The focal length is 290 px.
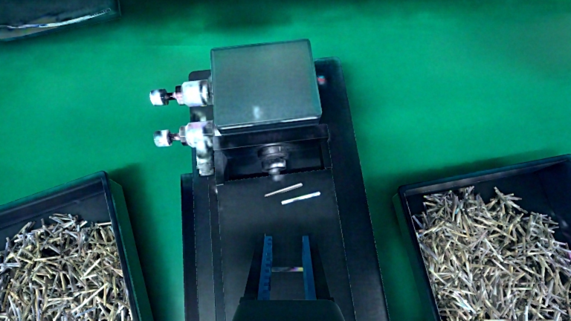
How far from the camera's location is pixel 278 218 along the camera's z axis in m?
0.18

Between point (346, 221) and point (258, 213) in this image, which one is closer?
point (258, 213)

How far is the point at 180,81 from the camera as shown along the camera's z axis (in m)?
0.34

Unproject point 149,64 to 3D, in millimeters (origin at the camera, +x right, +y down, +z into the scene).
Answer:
(-165, -117, 349)

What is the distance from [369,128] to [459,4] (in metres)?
0.21

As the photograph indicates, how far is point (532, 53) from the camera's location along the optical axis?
13.92 inches

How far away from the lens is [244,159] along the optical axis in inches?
8.11

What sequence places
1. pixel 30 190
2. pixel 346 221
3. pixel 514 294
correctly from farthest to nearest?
pixel 30 190 → pixel 514 294 → pixel 346 221

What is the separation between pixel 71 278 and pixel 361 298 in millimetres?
274

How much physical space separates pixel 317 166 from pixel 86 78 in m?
0.31

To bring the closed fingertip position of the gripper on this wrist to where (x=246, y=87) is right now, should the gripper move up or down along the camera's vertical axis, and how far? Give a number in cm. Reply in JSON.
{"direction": "up", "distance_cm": 9.3}

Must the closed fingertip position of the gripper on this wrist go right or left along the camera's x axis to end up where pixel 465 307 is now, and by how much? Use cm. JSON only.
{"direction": "right", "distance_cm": 17.0}

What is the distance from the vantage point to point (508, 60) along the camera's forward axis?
35.1cm

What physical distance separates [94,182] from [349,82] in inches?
11.60

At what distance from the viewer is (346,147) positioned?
0.875 feet

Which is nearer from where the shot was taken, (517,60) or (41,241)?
(41,241)

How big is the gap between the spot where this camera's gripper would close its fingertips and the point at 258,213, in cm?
3.2

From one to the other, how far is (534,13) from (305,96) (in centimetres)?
39.3

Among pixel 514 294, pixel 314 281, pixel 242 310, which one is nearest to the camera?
pixel 242 310

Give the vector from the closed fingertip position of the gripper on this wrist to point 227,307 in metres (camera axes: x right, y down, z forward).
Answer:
(-0.034, 0.038, 0.009)

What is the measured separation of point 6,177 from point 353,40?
0.43m

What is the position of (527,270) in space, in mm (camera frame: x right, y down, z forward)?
(241, 110, 286)

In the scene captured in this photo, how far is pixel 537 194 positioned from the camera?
0.31 metres

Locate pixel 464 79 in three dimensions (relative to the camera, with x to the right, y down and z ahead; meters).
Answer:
(0.215, -0.098, 0.345)

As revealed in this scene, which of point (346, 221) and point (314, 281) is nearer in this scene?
point (314, 281)

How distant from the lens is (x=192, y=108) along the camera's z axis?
0.906 feet

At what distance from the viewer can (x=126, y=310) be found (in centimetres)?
27.7
